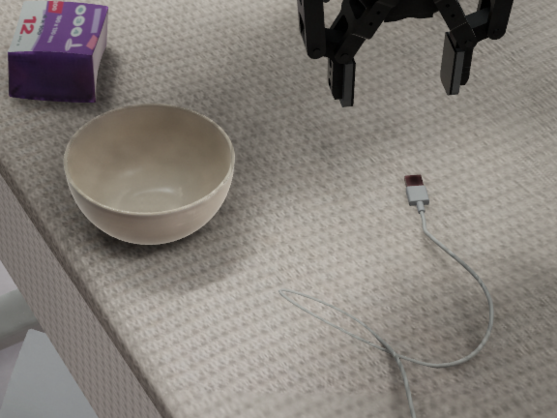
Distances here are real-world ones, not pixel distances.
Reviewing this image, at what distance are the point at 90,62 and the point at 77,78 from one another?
0.061 ft

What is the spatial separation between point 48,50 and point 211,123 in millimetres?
154

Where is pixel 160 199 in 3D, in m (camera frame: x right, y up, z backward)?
(-0.084, 0.006, -1.069)

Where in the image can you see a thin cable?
(471, 356)

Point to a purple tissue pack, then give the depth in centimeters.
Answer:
[41, 48], 112.8 centimeters

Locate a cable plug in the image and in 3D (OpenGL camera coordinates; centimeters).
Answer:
(412, 193), at (9.5, 1.1, -107.6)

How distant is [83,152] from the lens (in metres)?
1.054

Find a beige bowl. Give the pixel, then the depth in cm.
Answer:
[157,153], 108.1 cm

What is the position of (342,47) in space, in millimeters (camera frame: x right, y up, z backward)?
(40, 100, -936)

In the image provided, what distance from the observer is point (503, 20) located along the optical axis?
3.105ft

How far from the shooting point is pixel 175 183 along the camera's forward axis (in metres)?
1.076

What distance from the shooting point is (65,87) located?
3.752ft

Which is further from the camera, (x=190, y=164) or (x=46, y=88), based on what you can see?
(x=46, y=88)

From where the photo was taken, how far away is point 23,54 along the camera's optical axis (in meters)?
1.129

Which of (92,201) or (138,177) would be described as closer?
(92,201)

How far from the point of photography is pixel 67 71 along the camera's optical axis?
3.722 feet

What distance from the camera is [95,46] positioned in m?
1.136

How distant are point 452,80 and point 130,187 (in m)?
0.248

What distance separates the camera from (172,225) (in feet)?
3.277

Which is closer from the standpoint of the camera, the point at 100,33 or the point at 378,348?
the point at 378,348

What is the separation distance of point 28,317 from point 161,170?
88.9cm
